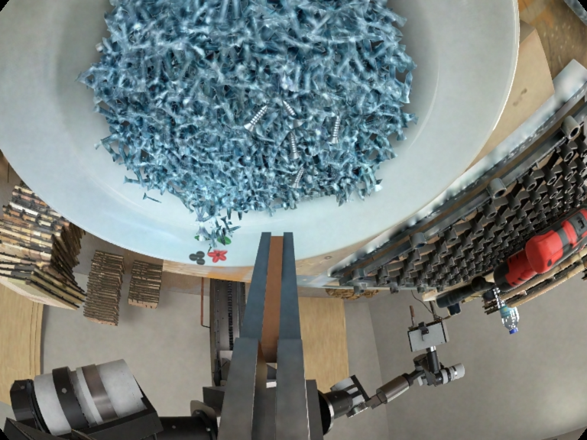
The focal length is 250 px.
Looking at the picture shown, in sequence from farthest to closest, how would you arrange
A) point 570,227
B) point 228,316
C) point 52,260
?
1. point 228,316
2. point 52,260
3. point 570,227

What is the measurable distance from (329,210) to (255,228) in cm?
4.5

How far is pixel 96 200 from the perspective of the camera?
0.322ft

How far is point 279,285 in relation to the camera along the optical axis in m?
0.08

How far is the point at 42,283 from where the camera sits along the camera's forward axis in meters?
0.47

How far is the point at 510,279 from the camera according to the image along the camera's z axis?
0.27 meters

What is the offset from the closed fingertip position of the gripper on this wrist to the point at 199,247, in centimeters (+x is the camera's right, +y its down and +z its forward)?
(-5.2, 0.5, 4.4)

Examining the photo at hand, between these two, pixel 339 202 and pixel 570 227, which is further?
pixel 570 227

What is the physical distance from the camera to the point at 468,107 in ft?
0.25

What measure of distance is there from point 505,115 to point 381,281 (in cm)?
20.7

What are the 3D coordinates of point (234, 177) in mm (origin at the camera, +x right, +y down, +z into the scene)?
(-30, -21, 122)

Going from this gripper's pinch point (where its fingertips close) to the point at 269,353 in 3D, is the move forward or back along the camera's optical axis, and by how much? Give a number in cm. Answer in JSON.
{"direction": "back", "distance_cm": 3.8}

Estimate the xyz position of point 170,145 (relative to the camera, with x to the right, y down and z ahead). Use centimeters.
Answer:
(-5.6, -3.4, 10.0)

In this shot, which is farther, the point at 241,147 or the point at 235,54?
the point at 241,147

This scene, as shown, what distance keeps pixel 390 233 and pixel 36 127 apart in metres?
0.24

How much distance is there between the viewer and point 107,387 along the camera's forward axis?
0.15m

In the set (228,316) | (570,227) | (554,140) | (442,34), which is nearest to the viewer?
(442,34)

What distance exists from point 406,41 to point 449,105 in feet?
0.10

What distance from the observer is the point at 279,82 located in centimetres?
8.1

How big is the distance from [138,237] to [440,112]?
16.7cm

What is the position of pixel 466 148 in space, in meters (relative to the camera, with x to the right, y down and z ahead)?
(0.080, -0.033, 0.092)

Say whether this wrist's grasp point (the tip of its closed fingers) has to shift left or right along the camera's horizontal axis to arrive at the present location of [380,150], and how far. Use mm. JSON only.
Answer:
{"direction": "right", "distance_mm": 48}

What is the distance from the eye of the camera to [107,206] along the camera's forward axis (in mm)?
104

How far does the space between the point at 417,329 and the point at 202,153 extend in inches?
36.43

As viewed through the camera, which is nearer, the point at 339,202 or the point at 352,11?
the point at 352,11

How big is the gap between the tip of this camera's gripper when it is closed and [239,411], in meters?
0.07

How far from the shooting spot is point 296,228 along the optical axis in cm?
14.8
